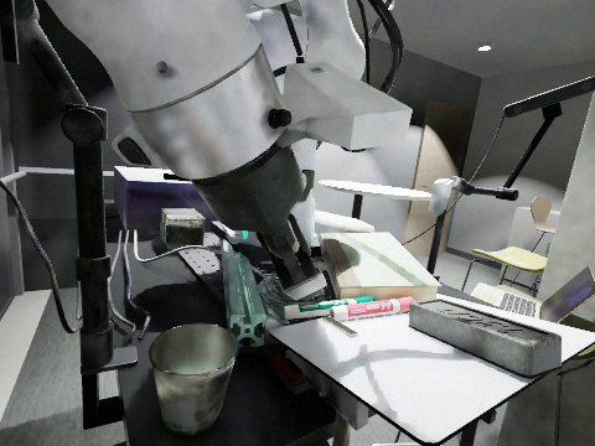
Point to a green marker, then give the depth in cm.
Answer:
(311,311), 39.1 cm

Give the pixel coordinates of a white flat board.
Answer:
[376, 369]

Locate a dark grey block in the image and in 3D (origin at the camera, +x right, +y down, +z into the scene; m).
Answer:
[507,335], at (0.175, 0.093, 0.268)

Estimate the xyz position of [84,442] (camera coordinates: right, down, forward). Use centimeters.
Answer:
(-86.3, 89.0, 124.3)

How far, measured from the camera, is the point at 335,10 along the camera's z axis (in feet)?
1.580

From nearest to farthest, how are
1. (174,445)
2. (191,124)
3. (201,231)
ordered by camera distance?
1. (191,124)
2. (174,445)
3. (201,231)

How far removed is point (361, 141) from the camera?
17.8 centimetres

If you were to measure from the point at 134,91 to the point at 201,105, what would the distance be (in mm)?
33

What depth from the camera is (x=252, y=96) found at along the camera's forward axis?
0.166 m

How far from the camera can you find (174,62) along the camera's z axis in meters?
0.143

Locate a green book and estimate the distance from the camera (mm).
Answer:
(355, 265), 479 mm

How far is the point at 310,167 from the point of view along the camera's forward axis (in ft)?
1.816

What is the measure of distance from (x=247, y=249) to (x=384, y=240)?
25.2 centimetres

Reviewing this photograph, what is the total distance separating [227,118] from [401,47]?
0.166 meters

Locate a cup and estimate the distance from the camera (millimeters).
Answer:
[186,388], 224 millimeters

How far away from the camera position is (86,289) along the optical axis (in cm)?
27.9

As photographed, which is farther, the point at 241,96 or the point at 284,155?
the point at 284,155

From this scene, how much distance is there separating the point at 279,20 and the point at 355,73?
0.497 ft

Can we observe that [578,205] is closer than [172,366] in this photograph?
No

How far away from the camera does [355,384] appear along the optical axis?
0.242 m

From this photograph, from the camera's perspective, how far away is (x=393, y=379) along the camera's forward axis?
0.250 meters

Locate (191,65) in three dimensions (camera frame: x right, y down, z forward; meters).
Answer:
(-0.050, -0.074, 0.145)
